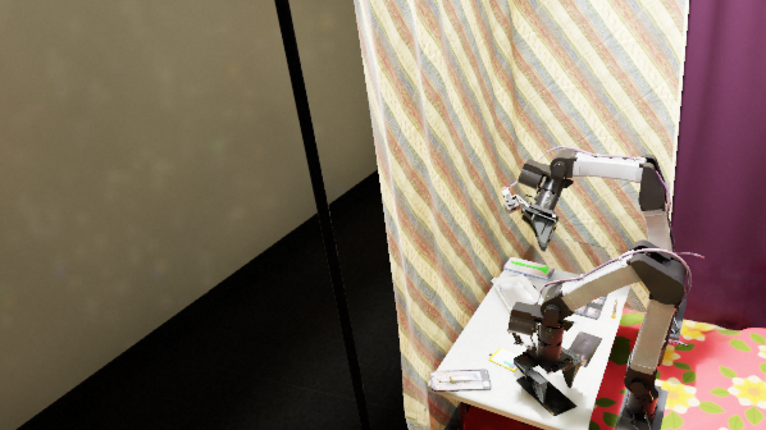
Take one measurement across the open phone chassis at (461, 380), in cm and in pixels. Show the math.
True size ~ 15.4 cm
Edge pixels: (430, 380), (490, 380)
Apparent size = 490 - 430 = 60 px
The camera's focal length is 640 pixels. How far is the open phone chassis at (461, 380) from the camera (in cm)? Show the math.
Depth = focal length * true size / apparent size = 640 * 15.4 / 60 = 164.3 cm
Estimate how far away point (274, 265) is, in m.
2.860
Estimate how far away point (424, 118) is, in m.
1.485
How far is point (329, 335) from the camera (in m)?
2.317
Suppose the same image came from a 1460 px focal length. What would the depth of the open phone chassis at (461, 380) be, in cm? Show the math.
Depth = focal length * true size / apparent size = 1460 * 15.4 / 60 = 374.7 cm
